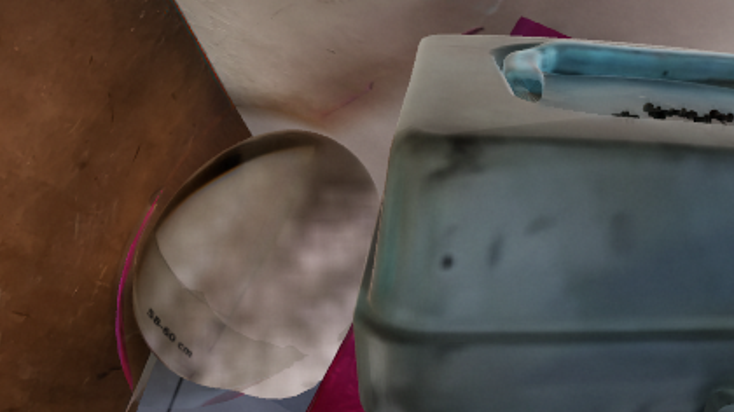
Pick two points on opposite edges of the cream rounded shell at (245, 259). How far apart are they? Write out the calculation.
Actual size ≈ 22.9 cm
Endpoints: (212, 404), (275, 131)
Size in pixels = sqrt((275 - 212)^2 + (404 - 131)^2) = 280 px
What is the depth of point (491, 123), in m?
0.070
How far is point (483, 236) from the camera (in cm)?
6.7
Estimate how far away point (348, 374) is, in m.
0.243
